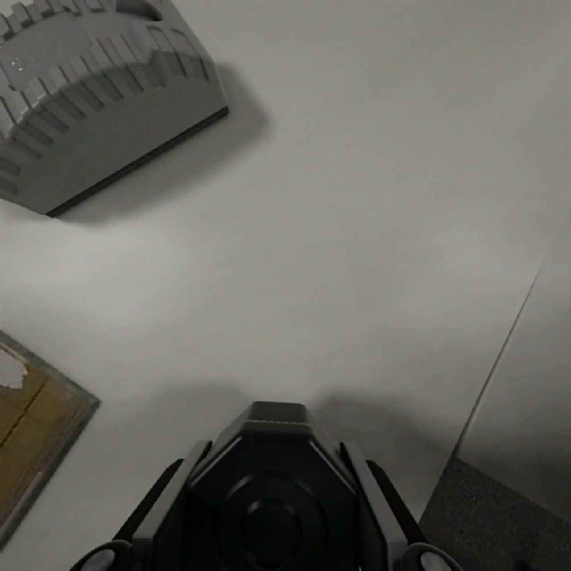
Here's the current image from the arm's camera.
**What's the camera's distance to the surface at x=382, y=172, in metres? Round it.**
Its depth is about 0.14 m.

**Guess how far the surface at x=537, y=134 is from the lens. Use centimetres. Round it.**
Looks like 14 cm.

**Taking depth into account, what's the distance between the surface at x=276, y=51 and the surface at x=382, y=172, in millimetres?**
Approximately 117 mm.

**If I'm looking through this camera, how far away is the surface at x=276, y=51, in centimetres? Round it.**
The camera is 15 cm from the surface at x=276, y=51.

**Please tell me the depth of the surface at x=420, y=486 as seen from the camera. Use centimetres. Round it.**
That's 12 cm.

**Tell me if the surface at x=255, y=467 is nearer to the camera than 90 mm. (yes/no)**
yes

